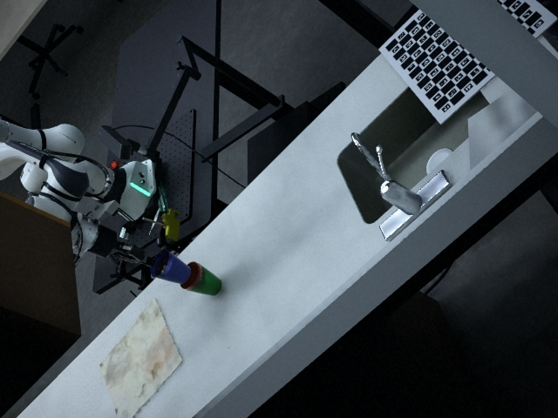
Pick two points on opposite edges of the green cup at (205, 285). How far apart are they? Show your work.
Real size ≈ 6.2 cm
Opposite edges: (202, 294), (210, 272)
Apparent size = √((210 - 202)² + (294 - 272)²) = 23 px
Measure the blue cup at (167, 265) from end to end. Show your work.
Real size ≈ 9.7 cm
Opposite edges: (156, 261), (189, 275)
Apparent size = √((189 - 156)² + (275 - 261)²) = 36 px
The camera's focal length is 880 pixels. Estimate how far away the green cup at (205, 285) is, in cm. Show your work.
Distance from the camera = focal length · real size / apparent size = 880 · 6.2 / 23 = 237.2 cm
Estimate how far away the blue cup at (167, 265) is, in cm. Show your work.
Distance from the camera = focal length · real size / apparent size = 880 · 9.7 / 36 = 237.1 cm
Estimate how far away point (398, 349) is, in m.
2.452
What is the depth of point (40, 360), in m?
1.804
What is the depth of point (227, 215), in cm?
248.4
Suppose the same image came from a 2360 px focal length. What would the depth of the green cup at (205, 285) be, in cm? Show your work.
Distance from the camera = focal length · real size / apparent size = 2360 · 6.2 / 23 = 636.2 cm
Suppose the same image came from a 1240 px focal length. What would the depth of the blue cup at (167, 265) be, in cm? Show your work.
Distance from the camera = focal length · real size / apparent size = 1240 · 9.7 / 36 = 334.1 cm
